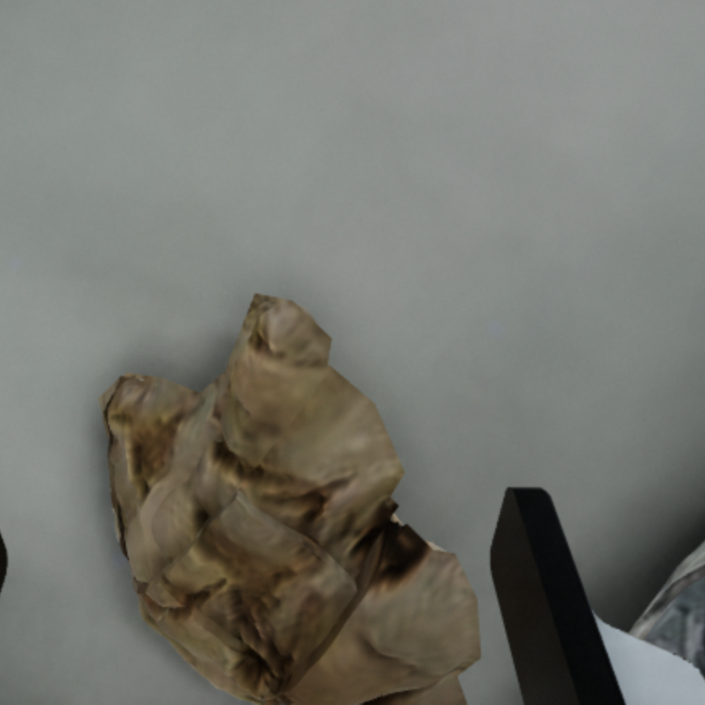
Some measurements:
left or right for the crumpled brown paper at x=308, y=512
right

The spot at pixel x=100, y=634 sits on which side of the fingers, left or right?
left

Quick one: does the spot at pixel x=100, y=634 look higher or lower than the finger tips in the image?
lower

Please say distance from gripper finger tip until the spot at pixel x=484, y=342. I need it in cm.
9.9

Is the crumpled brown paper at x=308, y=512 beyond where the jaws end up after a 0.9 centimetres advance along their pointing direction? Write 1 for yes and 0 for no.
1

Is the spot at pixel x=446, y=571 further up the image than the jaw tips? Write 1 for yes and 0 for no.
0

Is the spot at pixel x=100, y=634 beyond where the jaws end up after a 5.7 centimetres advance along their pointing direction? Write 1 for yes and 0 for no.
0

